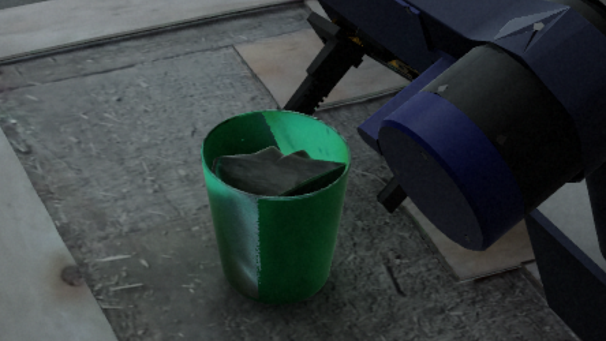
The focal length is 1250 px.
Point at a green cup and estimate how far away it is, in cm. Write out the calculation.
Location: (295, 258)
Opposite edges: (276, 109), (276, 303)
Span in the image = 303 − 109 = 194 px
True span ≈ 11.0 cm
Distance = focal length × true span ÷ span in the image = 1250 × 11.0 ÷ 194 = 70.9 cm
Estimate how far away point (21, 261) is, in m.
0.718
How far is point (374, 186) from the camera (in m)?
0.806
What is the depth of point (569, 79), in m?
0.385
